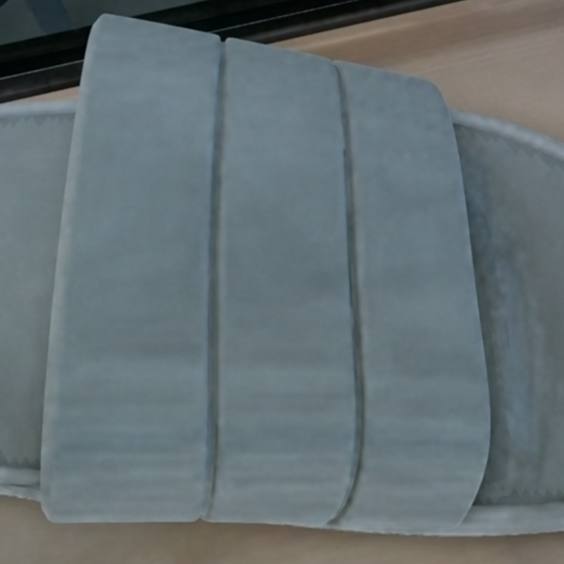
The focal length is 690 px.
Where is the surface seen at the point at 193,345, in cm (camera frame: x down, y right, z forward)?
(1.0, -1.3, 10.3)

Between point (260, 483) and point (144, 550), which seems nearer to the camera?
point (260, 483)

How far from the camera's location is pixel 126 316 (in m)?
0.102

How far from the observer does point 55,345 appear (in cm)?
9.9

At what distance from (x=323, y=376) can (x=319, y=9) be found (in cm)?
14.1

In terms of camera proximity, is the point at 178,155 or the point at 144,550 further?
the point at 144,550

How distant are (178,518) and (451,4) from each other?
0.170 m

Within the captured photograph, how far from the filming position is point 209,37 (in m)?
0.133

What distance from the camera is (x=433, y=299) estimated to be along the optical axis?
11.6 cm

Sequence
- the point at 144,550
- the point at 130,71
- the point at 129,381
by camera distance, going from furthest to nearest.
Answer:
the point at 144,550
the point at 130,71
the point at 129,381

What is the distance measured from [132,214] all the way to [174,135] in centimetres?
1.7

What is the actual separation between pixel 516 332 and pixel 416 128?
0.159 ft

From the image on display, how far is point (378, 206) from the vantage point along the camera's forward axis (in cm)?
12.1

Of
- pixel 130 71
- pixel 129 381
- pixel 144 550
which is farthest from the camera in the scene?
pixel 144 550

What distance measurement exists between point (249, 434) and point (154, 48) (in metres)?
0.071

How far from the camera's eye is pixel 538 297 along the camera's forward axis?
0.488ft

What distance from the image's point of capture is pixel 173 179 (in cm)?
11.3

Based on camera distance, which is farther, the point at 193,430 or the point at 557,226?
the point at 557,226

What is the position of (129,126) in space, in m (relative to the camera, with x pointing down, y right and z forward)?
(-0.026, -0.026, 0.115)

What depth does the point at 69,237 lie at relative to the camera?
0.344 feet

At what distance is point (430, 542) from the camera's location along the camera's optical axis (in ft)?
0.492

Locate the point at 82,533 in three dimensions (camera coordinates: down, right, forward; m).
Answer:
(0.056, -0.044, 0.152)
